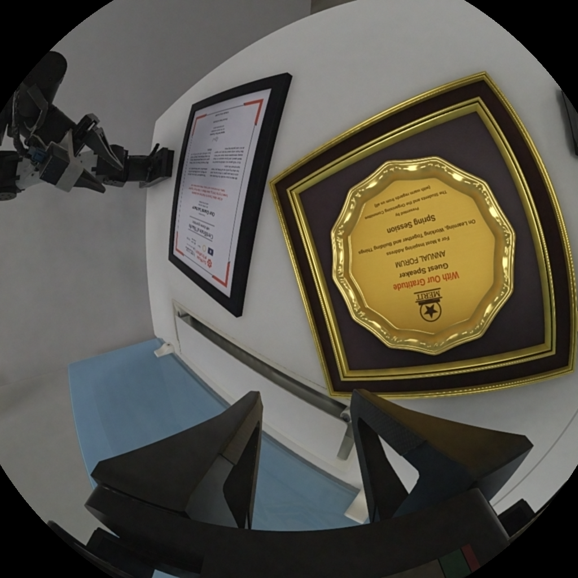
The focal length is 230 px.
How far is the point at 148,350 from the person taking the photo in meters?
0.545

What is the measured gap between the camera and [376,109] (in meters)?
0.158

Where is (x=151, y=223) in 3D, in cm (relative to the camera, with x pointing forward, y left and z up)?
(53.7, 37.1, 17.7)

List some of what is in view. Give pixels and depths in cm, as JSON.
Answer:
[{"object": "black framed certificate", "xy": [218, 160], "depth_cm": 29.8}, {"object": "cable tray lid", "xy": [304, 421], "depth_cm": 28.0}, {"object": "gold framed plaque", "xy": [368, 232], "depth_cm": 18.2}]

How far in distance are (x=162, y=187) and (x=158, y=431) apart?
51.8cm

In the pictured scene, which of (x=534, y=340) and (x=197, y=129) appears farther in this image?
(x=197, y=129)

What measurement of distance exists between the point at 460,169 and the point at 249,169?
230 mm

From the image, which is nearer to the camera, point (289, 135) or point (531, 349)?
point (531, 349)

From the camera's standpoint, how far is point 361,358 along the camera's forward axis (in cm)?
20.6

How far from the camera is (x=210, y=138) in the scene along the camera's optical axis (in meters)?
0.305

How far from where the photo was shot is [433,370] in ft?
0.517

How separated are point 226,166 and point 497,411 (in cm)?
42.4

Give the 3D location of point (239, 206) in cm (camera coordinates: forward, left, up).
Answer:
(28.2, 6.3, 10.5)

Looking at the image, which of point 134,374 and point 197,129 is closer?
point 197,129

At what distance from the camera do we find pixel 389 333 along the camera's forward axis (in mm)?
179

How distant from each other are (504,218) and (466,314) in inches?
3.01

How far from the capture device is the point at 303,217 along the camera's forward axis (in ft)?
0.714

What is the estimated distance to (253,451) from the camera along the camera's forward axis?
0.075 m
